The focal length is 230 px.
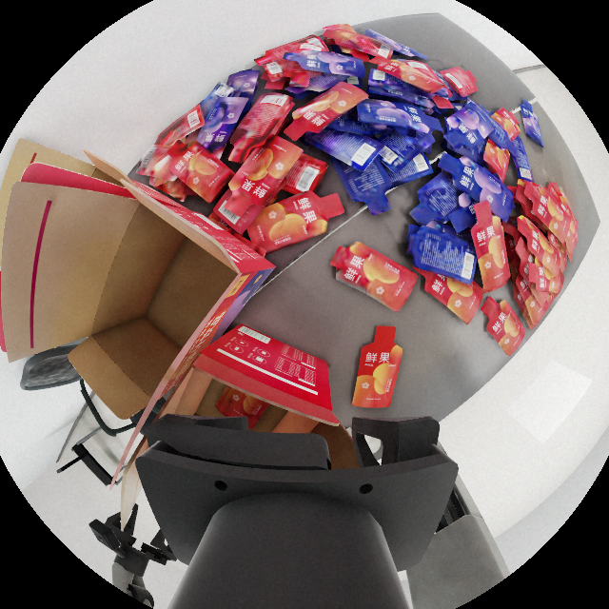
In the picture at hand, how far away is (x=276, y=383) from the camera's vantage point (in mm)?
239

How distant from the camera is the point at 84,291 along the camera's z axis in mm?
193

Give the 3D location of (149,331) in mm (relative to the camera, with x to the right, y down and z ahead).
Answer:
(-272, 48, 348)

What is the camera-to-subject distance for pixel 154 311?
1.197ft

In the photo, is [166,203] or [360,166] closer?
[166,203]

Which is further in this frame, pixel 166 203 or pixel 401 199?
pixel 401 199

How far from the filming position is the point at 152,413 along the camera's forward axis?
81.1cm

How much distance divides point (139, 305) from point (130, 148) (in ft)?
1.02

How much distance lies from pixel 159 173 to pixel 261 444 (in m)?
0.42

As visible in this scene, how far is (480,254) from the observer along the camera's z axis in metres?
0.29

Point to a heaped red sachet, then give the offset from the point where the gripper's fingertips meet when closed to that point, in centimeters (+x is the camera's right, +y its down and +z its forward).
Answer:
(377,49), offset (13.9, -56.3, 8.4)

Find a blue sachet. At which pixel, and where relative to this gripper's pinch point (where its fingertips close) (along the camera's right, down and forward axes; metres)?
(372, 177), offset (0.102, -0.270, 0.148)

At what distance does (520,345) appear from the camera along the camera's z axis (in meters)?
0.33

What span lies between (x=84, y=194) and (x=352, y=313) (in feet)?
1.19

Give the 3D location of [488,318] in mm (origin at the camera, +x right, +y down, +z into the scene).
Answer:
(320, 24, 319)

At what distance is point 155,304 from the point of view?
361 millimetres

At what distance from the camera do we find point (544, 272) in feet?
0.85

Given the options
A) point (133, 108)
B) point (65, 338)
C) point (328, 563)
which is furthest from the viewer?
point (133, 108)

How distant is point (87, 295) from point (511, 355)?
2.304ft
